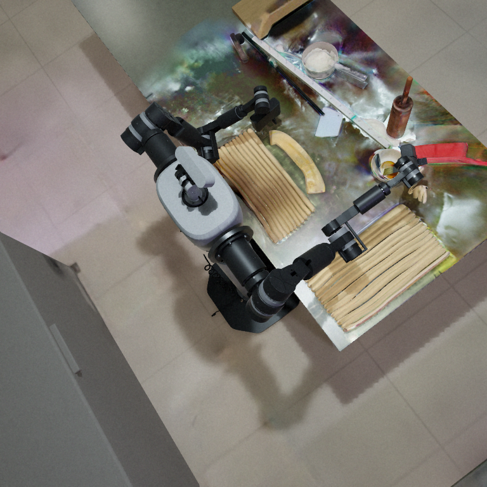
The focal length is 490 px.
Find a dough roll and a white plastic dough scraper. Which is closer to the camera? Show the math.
Dough roll: at (359, 316), depth ≈ 199.6 cm
White plastic dough scraper: at (324, 127), depth ≈ 229.6 cm
Compare the depths: 199.6 < 229.6
Closer to the camera: dough roll
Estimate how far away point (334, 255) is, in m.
1.70
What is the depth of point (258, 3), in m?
2.52
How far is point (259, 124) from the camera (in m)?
2.17
